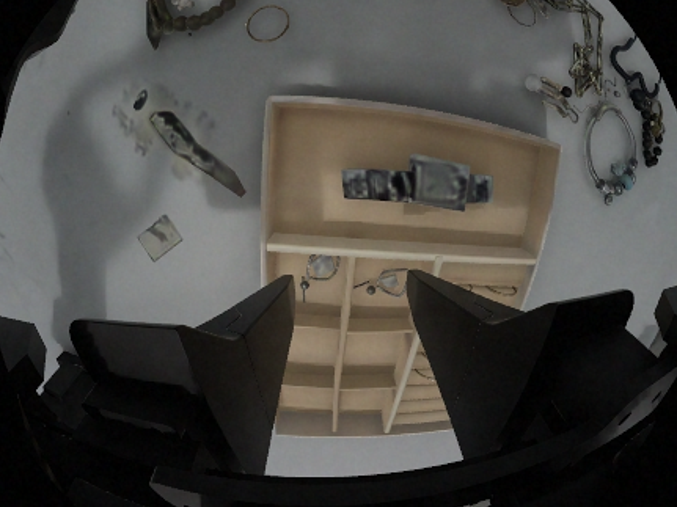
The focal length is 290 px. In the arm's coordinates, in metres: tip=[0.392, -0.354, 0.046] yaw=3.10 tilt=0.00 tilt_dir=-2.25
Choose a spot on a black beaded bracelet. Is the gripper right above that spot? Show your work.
Black beaded bracelet: at (646, 154)
Spot straight below the gripper: (345, 247)
Error right in the picture ≈ 0.250 m
Error up in the picture ≈ 0.070 m
Picture right, in the arm's axes = (cos(yaw), sin(yaw)) = (cos(3.10), sin(3.10)) = (-0.999, 0.042)
Picture up, in the arm's axes = (-sin(yaw), cos(yaw)) = (-0.042, -0.999)
Move = error right · picture right + error up · picture up = 0.250 · (-0.999, 0.042) + 0.070 · (-0.042, -0.999) = (-0.253, -0.059) m
Goal = tip + move = (0.392, -0.354) + (-0.253, -0.059) = (0.139, -0.413) m
Distance to move = √((-0.253)² + (-0.059)²) = 0.260 m
Lined up (within 0.02 m)? 0.260 ≥ 0.02, so no
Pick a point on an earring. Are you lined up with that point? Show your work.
Earring: at (322, 262)
Spot straight below the gripper: (345, 247)
Error right in the picture ≈ -0.013 m
Error up in the picture ≈ -0.010 m
Picture right, in the arm's axes = (cos(yaw), sin(yaw)) = (cos(3.10), sin(3.10)) = (-0.999, 0.042)
Picture up, in the arm's axes = (-sin(yaw), cos(yaw)) = (-0.042, -0.999)
Move = error right · picture right + error up · picture up = -0.013 · (-0.999, 0.042) + (-0.010) · (-0.042, -0.999) = (0.013, 0.009) m
Goal = tip + move = (0.392, -0.354) + (0.013, 0.009) = (0.405, -0.345) m
Distance to move = √(0.013² + 0.009²) = 0.016 m
Lined up (within 0.02 m)? 0.016 < 0.02, so yes
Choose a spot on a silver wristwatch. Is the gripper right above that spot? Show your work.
Silver wristwatch: at (442, 175)
Spot straight below the gripper: (345, 247)
Error right in the picture ≈ 0.046 m
Error up in the picture ≈ 0.038 m
Picture right, in the arm's axes = (cos(yaw), sin(yaw)) = (cos(3.10), sin(3.10)) = (-0.999, 0.042)
Picture up, in the arm's axes = (-sin(yaw), cos(yaw)) = (-0.042, -0.999)
Move = error right · picture right + error up · picture up = 0.046 · (-0.999, 0.042) + 0.038 · (-0.042, -0.999) = (-0.048, -0.036) m
Goal = tip + move = (0.392, -0.354) + (-0.048, -0.036) = (0.344, -0.390) m
Distance to move = √((-0.048)² + (-0.036)²) = 0.060 m
Lined up (within 0.02 m)? 0.060 ≥ 0.02, so no
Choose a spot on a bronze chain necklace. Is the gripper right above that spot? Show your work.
Bronze chain necklace: at (592, 77)
Spot straight below the gripper: (345, 247)
Error right in the picture ≈ 0.170 m
Error up in the picture ≈ 0.113 m
Picture right, in the arm's axes = (cos(yaw), sin(yaw)) = (cos(3.10), sin(3.10)) = (-0.999, 0.042)
Picture up, in the arm's axes = (-sin(yaw), cos(yaw)) = (-0.042, -0.999)
Move = error right · picture right + error up · picture up = 0.170 · (-0.999, 0.042) + 0.113 · (-0.042, -0.999) = (-0.175, -0.106) m
Goal = tip + move = (0.392, -0.354) + (-0.175, -0.106) = (0.217, -0.460) m
Distance to move = √((-0.175)² + (-0.106)²) = 0.205 m
Lined up (within 0.02 m)? 0.205 ≥ 0.02, so no
